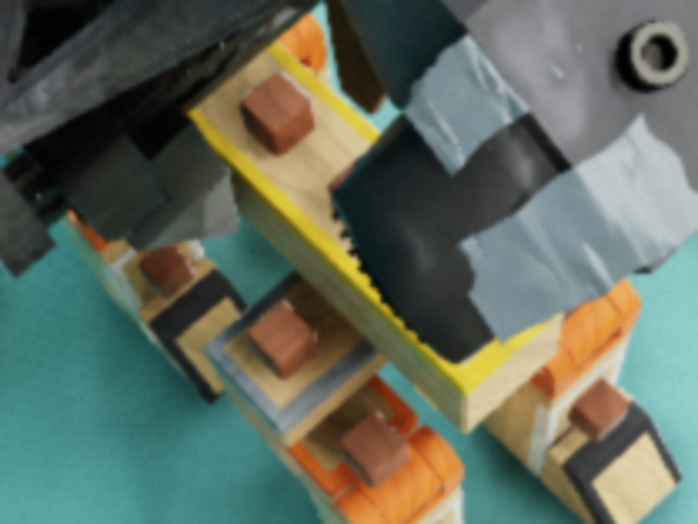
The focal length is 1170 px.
In this image, the depth of the grey-trimmed wooden block located at (285, 345) is roughly 28.4 cm.
The camera sees the orange-trimmed wooden block located at (359, 442) at a depth of 28.8 cm.
Along the camera's viewing axis, point (205, 428) is 40.7 cm out.
The 3D distance between the orange-trimmed wooden block located at (359, 442) and the white-trimmed wooden block located at (522, 442) comes to 10.0 cm.
The image puts the white-trimmed wooden block located at (522, 442) at a depth of 37.3 cm.
